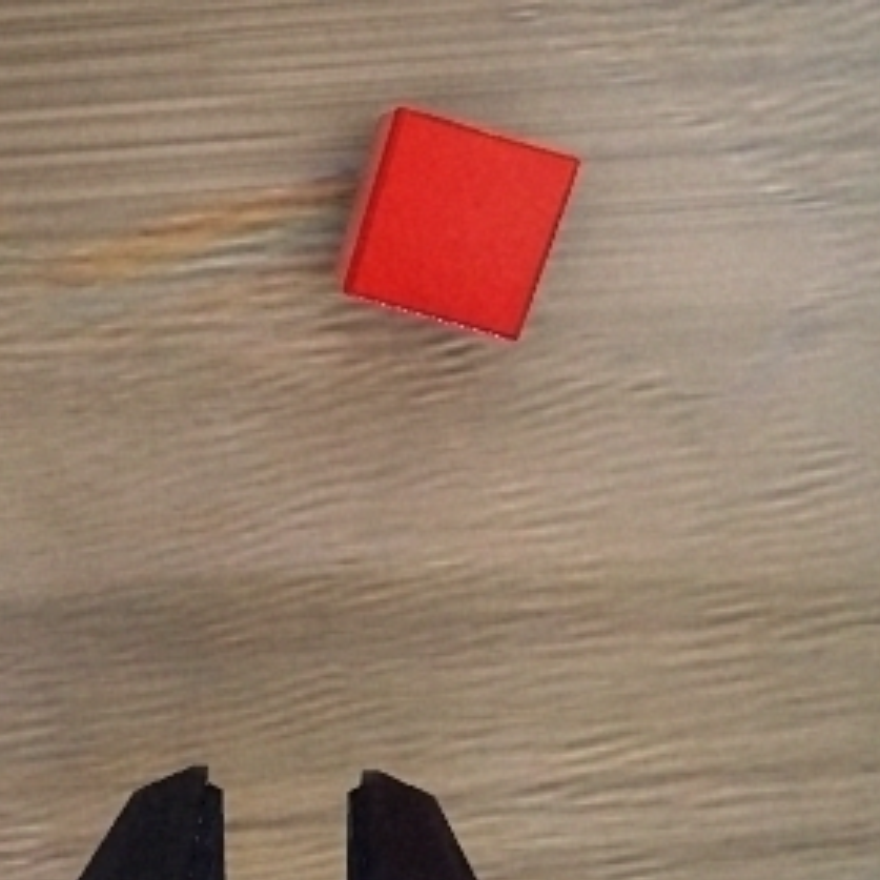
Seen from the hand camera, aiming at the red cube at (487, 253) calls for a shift up.
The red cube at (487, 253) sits 5.8 inches from the camera.
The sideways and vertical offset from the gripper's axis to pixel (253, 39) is 0.3 inches to the left and 4.4 inches up.
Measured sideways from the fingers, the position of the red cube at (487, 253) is 1.2 inches to the right.
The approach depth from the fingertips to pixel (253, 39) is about 2.6 inches.
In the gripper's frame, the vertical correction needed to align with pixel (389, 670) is 0.5 inches down.
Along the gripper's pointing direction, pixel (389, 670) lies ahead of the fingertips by 2.6 inches.
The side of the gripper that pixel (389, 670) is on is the right.
